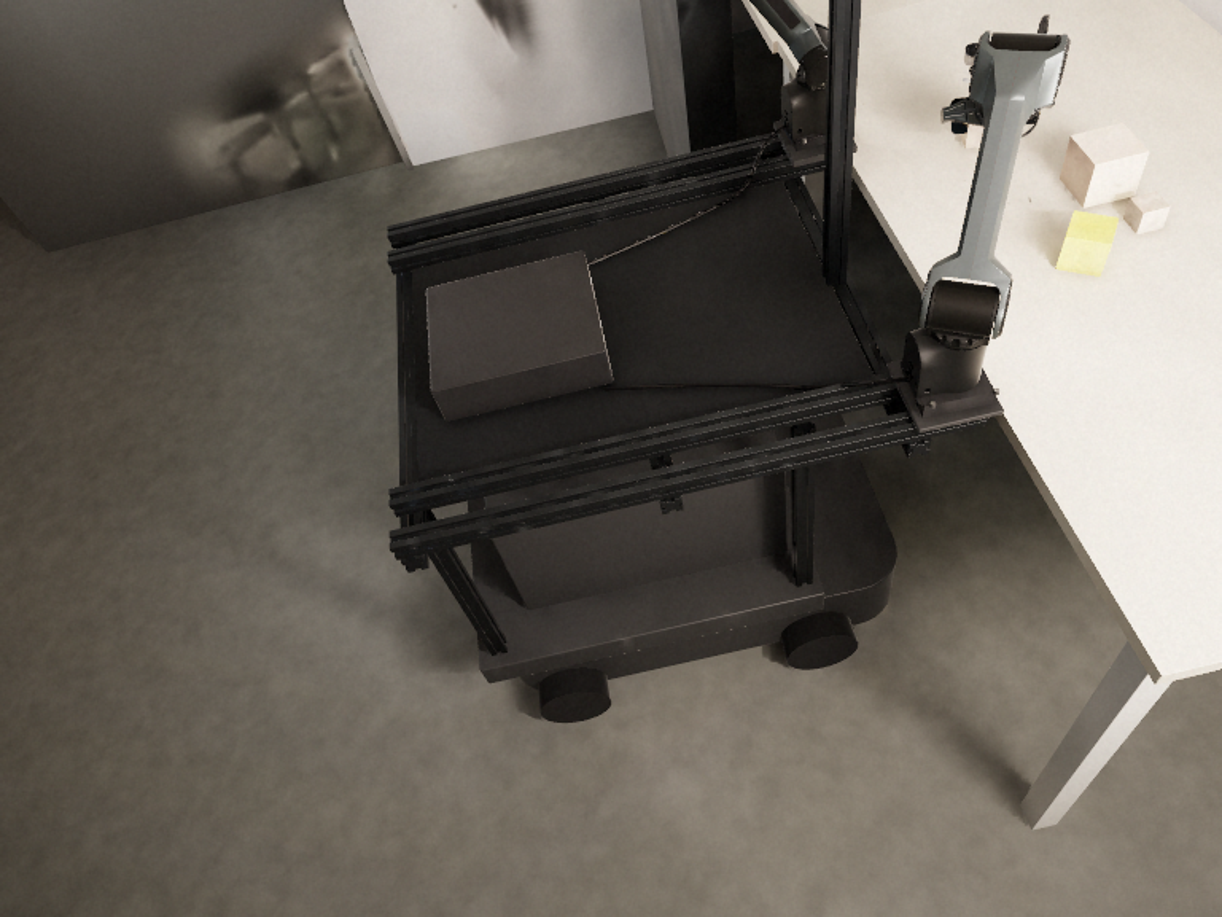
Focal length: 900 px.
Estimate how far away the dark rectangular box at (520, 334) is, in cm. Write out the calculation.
True size: about 26.0 cm
Opposite edges: (429, 356), (599, 316)
Size in the image = sqrt((599 - 429)^2 + (356 - 316)^2) = 175 px
Distance = focal length * true size / size in the image = 900 * 26.0 / 175 = 133.7 cm
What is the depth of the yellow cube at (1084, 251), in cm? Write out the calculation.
True size: about 8.6 cm
Opposite edges: (1078, 273), (1097, 213)
Size in the image = sqrt((1097 - 1078)^2 + (273 - 213)^2) = 63 px
Distance = focal length * true size / size in the image = 900 * 8.6 / 63 = 122.9 cm
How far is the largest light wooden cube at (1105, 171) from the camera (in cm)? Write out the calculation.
True size: about 11.1 cm
Opposite edges: (1095, 128), (1113, 200)
Size in the image = sqrt((1113 - 1095)^2 + (200 - 128)^2) = 74 px
Distance = focal length * true size / size in the image = 900 * 11.1 / 74 = 135.0 cm
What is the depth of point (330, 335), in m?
2.646
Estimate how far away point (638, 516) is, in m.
1.511
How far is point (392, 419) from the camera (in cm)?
240.0
